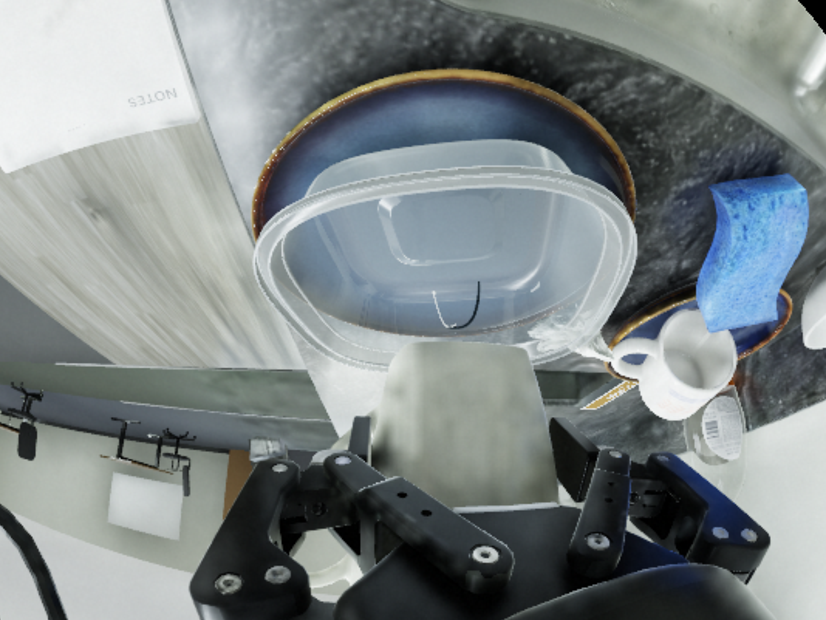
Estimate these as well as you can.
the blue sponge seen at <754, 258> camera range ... 15.1 cm.
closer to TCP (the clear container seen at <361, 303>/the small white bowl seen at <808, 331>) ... The clear container.
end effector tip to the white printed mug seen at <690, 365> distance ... 33.4 cm.
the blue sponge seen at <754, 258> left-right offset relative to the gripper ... 20.0 cm right.
